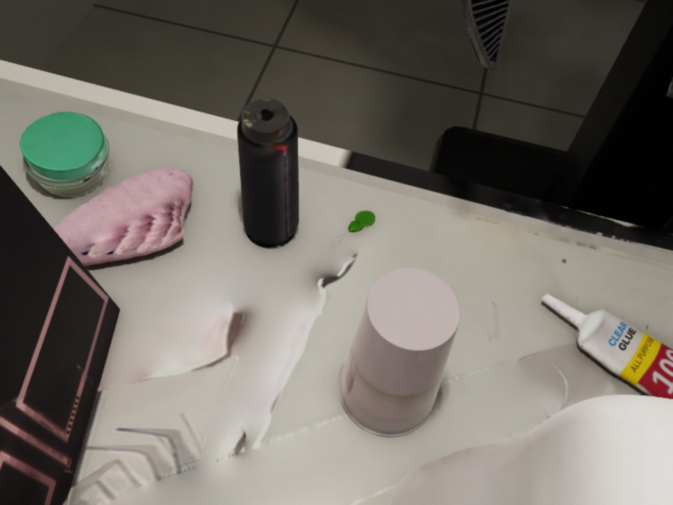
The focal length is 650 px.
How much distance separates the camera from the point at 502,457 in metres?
0.245

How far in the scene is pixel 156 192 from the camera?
0.513m

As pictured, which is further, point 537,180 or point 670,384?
point 537,180

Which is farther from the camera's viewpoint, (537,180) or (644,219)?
(537,180)

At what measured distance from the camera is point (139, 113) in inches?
22.97

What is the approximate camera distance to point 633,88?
0.821m

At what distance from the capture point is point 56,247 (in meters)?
0.408

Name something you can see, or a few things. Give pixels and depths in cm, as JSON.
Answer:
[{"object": "pale pink cup", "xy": [379, 391], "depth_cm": 40.5}, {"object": "black cylinder", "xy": [261, 190], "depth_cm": 46.9}, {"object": "small green-lidded jar", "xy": [88, 182], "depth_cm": 53.6}]

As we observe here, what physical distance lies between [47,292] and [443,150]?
103.3 centimetres

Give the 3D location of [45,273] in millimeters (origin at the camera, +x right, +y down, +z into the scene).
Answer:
(-178, 13, 395)

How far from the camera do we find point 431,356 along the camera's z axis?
0.367 m

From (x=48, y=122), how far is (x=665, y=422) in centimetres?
52.2

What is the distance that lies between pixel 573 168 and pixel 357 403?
0.732 meters

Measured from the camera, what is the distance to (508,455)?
0.781 feet

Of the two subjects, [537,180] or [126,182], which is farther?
[537,180]

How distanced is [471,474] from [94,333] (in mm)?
292

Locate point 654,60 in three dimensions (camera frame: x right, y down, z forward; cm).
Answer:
(37.8, -22.9, 77.3)

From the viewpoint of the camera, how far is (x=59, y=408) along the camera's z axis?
0.407 metres
